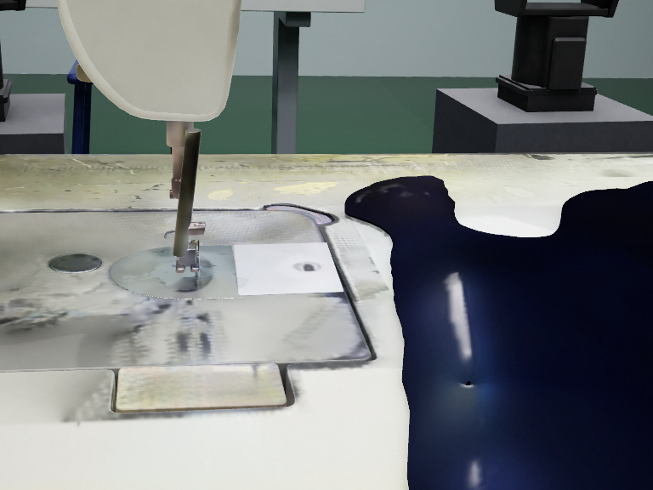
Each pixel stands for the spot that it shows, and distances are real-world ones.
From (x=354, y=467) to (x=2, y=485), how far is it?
10.1 centimetres

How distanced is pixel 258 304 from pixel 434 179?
0.198 metres

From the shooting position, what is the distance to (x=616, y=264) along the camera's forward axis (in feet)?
1.455

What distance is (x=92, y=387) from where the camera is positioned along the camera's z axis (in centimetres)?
33.9

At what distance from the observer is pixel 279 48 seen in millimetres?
1892

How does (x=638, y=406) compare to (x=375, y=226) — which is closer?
(x=638, y=406)

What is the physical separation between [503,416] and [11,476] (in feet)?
0.486

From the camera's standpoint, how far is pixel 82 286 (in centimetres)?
42.3

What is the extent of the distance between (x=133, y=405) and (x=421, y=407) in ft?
0.309

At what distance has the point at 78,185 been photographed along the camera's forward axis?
22.13 inches

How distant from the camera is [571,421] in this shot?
0.309 m

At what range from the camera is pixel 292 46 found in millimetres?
1893

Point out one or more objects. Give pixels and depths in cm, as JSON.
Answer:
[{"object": "sewing machine slide plate", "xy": [259, 273], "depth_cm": 44.4}]

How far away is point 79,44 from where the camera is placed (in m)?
0.373

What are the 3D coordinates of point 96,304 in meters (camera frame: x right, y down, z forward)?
(-0.093, 0.024, 0.405)

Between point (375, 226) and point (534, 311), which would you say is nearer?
point (534, 311)

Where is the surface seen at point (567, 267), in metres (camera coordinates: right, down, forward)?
(0.105, 0.010, 0.437)

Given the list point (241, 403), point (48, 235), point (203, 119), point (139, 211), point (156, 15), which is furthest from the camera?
point (139, 211)
